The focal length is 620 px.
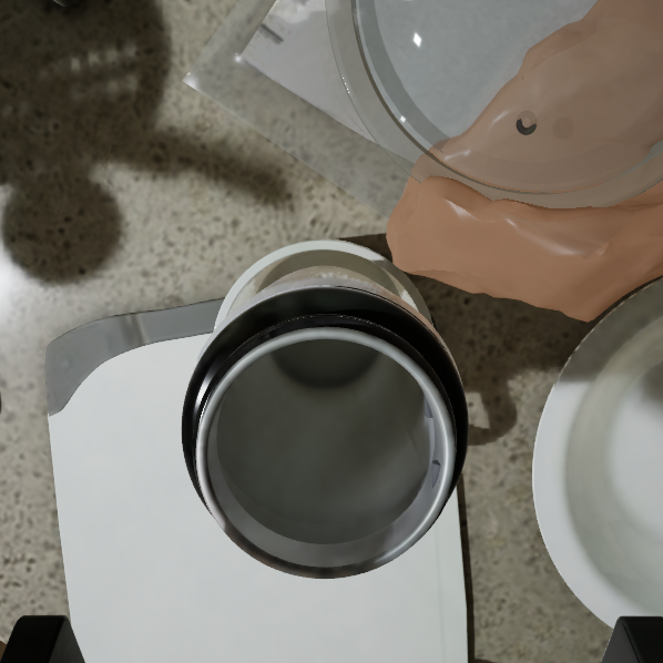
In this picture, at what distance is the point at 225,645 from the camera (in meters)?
0.387

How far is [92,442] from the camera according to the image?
1.212 feet

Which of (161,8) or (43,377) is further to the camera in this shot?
(43,377)

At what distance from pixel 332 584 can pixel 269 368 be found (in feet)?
0.513

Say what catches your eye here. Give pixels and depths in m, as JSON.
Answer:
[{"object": "white bottle", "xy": [337, 408], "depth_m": 0.291}, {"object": "orange plastic bag", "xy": [569, 271], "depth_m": 0.270}]

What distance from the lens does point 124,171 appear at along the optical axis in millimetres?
356

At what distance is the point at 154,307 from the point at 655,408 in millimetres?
300

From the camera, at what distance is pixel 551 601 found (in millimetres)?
390

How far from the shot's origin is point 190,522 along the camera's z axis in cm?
37.6

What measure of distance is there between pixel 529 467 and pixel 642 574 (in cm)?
8.6

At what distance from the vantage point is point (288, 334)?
0.413ft

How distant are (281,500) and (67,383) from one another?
233 mm

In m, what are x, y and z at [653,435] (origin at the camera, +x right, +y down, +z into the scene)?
(0.191, 0.061, 0.368)

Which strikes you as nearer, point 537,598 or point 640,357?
point 640,357

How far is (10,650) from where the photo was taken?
9.2cm

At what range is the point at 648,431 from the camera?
1.206 feet

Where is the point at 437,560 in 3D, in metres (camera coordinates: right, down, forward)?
(0.064, 0.138, 0.378)

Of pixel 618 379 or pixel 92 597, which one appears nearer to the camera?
pixel 618 379
